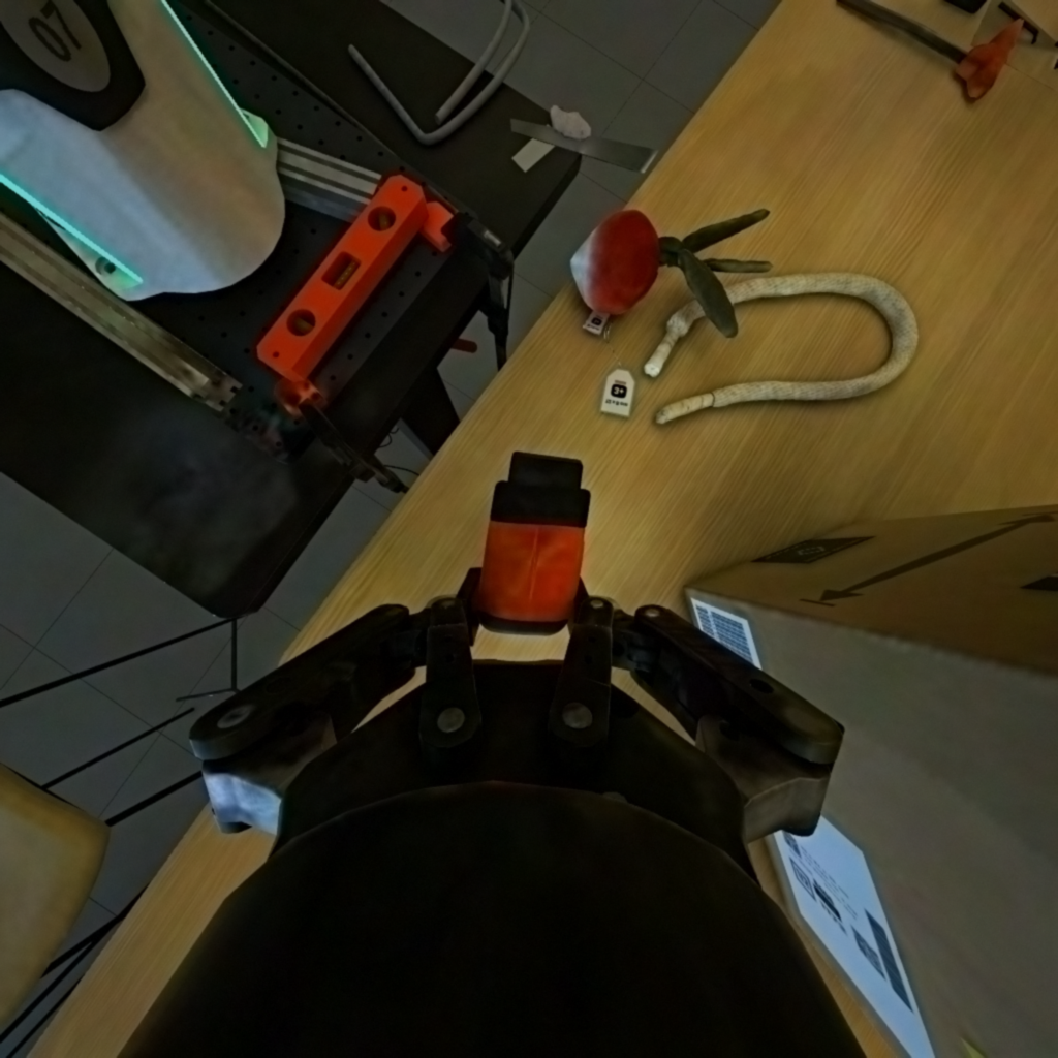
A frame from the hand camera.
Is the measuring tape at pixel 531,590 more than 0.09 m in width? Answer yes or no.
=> No.
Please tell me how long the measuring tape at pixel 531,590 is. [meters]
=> Maybe 0.073 m.
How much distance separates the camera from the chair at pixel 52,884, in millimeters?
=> The camera is 508 mm from the chair at pixel 52,884.
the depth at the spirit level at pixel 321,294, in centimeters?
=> Somewhere near 26.2 cm.
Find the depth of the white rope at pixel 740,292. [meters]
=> 0.335 m, roughly.
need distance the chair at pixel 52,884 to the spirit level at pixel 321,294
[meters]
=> I get 1.006 m.
